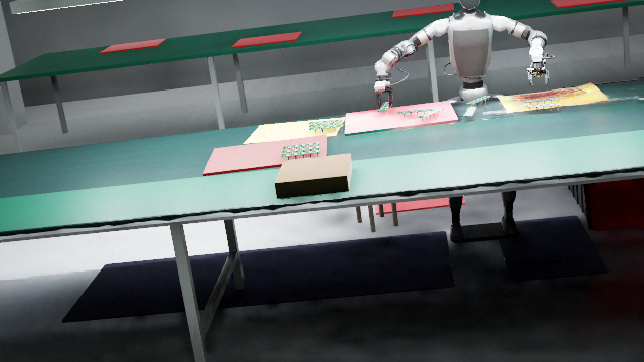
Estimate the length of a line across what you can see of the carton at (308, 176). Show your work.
True span ≈ 28.0 cm
Edge pixels: (275, 180), (351, 172)
Span in the image = √((351 − 275)² + (180 − 172)²) = 76 px
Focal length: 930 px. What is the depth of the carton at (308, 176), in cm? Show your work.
Depth = focal length × true span ÷ span in the image = 930 × 28.0 ÷ 76 = 342.6 cm
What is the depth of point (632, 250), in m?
4.241
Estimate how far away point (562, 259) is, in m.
4.234
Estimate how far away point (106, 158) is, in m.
4.216
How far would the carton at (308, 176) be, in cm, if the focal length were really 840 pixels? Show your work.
Depth = focal length × true span ÷ span in the image = 840 × 28.0 ÷ 76 = 309.5 cm
